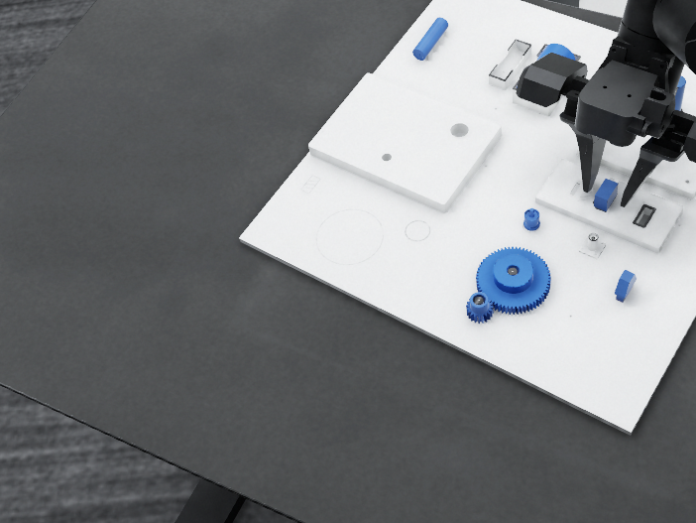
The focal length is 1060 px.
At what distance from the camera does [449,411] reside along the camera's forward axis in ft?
2.81

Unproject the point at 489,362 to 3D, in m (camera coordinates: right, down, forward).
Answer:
(0.115, 0.083, 0.872)

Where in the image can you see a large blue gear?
(537, 277)

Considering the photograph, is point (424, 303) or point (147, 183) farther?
point (147, 183)

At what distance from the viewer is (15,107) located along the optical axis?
111.6 cm

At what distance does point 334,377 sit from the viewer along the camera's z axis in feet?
2.92

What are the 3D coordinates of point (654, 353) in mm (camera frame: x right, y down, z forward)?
(245, 74, 856)

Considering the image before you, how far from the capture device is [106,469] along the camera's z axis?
5.561 feet

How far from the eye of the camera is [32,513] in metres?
1.67

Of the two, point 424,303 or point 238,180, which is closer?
point 424,303

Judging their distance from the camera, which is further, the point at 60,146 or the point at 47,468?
the point at 47,468

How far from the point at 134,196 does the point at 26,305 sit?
0.481 feet

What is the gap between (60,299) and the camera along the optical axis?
3.182ft

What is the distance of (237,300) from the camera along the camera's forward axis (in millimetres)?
944

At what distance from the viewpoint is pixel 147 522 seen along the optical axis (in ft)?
5.37

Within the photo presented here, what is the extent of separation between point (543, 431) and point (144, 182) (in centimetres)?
45.5

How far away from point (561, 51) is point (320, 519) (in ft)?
1.61

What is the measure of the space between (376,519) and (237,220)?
320 millimetres
